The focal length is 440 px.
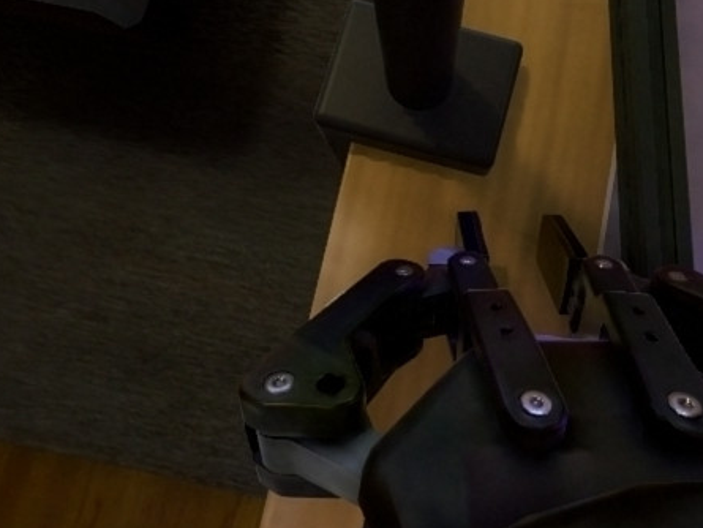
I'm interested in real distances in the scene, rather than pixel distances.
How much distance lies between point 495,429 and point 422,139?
133 millimetres

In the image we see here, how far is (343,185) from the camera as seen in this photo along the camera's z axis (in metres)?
0.197

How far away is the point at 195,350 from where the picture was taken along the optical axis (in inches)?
40.76

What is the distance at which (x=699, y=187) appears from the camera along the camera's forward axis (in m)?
0.162

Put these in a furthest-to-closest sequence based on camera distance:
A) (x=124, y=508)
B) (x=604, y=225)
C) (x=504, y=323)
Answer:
1. (x=124, y=508)
2. (x=604, y=225)
3. (x=504, y=323)

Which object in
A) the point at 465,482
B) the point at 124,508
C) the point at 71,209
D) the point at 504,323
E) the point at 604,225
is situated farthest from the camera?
the point at 71,209

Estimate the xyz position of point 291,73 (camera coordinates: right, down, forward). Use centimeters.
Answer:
(-12.4, -45.1, 106.9)

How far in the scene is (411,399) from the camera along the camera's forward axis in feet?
0.595

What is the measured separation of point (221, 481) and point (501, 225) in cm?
99.2

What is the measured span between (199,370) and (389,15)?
39.46 inches

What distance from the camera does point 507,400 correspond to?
0.070 meters

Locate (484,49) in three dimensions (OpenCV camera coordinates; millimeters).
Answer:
(59, -92, 178)

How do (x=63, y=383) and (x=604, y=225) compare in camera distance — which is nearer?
(x=604, y=225)

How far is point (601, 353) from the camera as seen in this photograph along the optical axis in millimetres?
86

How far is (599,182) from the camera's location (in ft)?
0.577

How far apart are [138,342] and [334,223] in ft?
3.233

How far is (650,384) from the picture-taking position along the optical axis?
0.069 meters

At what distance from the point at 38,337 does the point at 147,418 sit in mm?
300

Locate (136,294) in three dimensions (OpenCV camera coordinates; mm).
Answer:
(-449, 66, 1073)

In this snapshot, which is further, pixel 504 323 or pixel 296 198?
pixel 296 198

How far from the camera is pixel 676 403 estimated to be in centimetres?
6.5

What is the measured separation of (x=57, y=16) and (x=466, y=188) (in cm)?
98.9

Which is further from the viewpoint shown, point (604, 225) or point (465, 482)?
point (604, 225)
